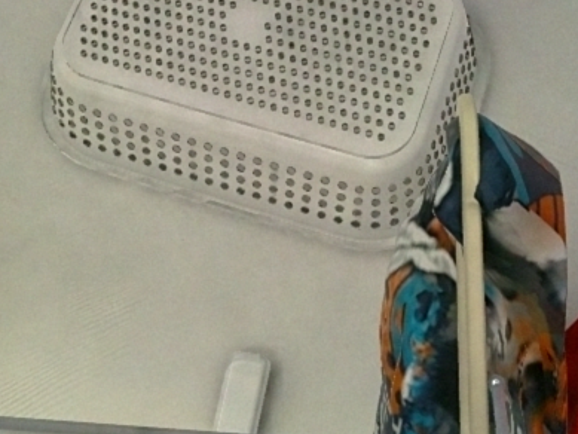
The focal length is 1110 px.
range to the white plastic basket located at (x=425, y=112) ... 82.7 centimetres
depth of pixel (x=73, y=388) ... 85.7 centimetres
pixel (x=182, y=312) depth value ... 87.1 centimetres
